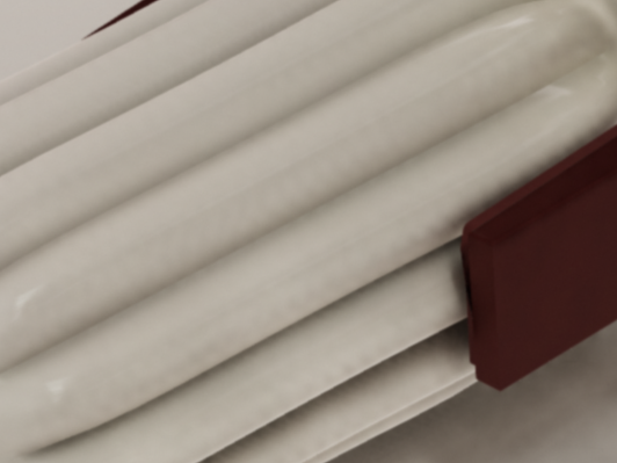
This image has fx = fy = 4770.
> Along the viewing direction, how far away is the spot at pixel x=447, y=322?
(A) 0.574 meters
(B) 1.003 meters
(C) 0.188 meters
(D) 0.329 meters
(A)
> Report the depth value at the spot at pixel x=312, y=192.
(A) 0.998 meters
(B) 0.561 meters
(C) 1.775 meters
(B)
> Distance from camera to the spot at pixel x=202, y=419: does it exceed 0.3 meters?
(A) No
(B) Yes
(B)
> is the camera less than 0.73 meters away from the spot at pixel x=397, y=0
(A) Yes
(B) No
(A)
> In this picture, how far from the camera is the spot at pixel x=142, y=74?
(A) 0.566 meters
(B) 0.360 meters
(A)
> What's the depth of the spot at pixel x=501, y=225 in this frame?
(A) 0.567 meters
(B) 0.281 meters
(C) 0.140 meters
(A)
